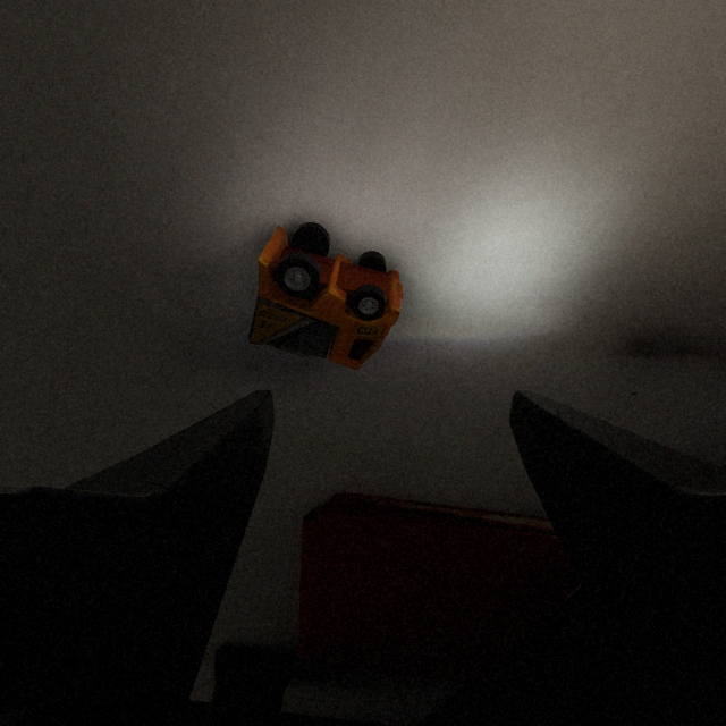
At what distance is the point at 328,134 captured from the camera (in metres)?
0.118

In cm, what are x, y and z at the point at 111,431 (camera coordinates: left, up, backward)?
(11.9, -3.3, -19.5)

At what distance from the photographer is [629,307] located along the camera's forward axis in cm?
14.7

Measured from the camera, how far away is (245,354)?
16.5 centimetres

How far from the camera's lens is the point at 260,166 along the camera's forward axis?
0.407ft

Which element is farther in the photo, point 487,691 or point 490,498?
point 487,691

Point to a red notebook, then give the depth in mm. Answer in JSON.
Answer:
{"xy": [365, 568], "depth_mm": 235}

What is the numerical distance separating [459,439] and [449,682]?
0.315 metres

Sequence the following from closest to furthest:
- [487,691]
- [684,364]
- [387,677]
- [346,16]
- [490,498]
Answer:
[346,16] < [684,364] < [490,498] < [387,677] < [487,691]

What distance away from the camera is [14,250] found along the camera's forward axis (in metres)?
0.143

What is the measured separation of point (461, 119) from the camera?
11.5 cm

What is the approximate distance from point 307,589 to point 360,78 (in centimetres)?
26.1

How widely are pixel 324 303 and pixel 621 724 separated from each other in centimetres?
33.9

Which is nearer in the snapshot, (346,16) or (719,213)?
(346,16)

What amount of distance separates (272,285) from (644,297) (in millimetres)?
128

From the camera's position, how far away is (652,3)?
9.9 centimetres

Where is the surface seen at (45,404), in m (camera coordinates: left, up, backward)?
(0.144, -0.019, -0.186)

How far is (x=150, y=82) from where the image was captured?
4.43 inches
